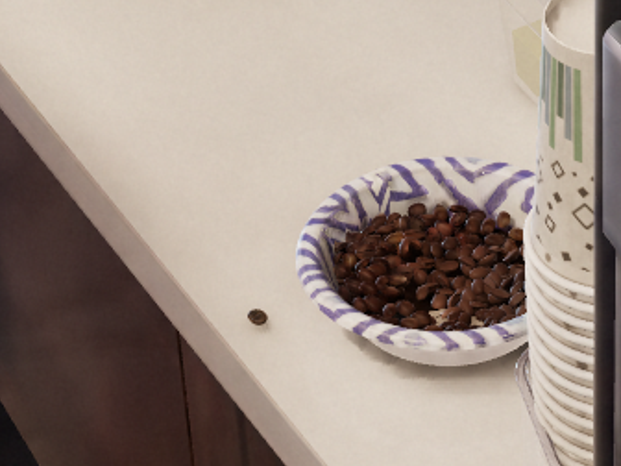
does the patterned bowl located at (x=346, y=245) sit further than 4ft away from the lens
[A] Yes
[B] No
A
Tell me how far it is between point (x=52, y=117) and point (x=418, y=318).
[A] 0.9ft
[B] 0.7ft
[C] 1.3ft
A
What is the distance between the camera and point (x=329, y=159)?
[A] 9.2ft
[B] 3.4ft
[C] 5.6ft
C
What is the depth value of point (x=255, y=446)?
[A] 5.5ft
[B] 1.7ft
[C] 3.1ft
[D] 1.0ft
A
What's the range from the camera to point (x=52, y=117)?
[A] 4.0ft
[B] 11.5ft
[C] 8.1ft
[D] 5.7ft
D
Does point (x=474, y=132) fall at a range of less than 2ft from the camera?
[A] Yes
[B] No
B
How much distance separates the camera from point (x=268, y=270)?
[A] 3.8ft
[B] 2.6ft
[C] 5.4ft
C
